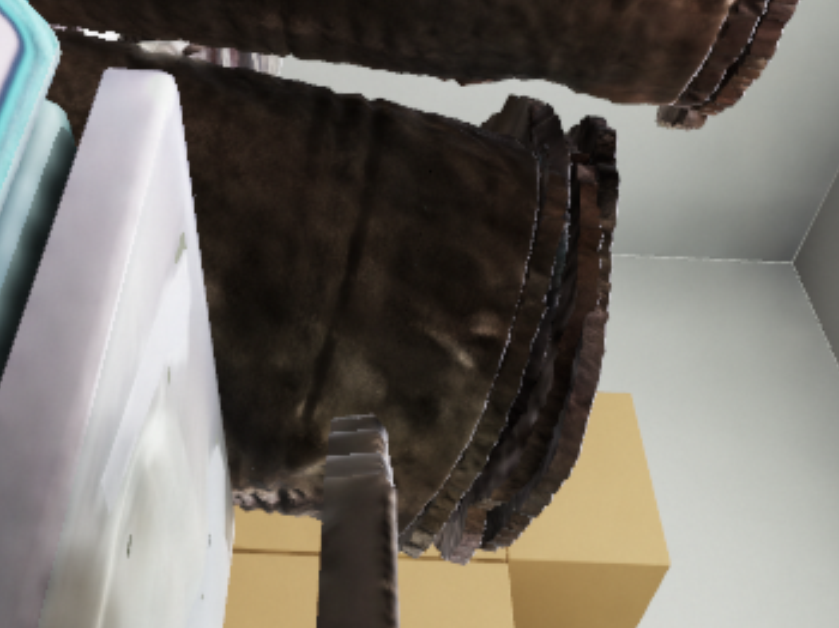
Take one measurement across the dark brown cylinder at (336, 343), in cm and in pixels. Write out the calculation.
Real size ≈ 18.6 cm
Endpoints: (299, 517), (390, 100)
Size in the image = sqrt((390 - 299)^2 + (517 - 100)^2) = 427 px
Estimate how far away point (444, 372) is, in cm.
34.7
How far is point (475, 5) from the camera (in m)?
0.34
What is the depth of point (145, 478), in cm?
22.1
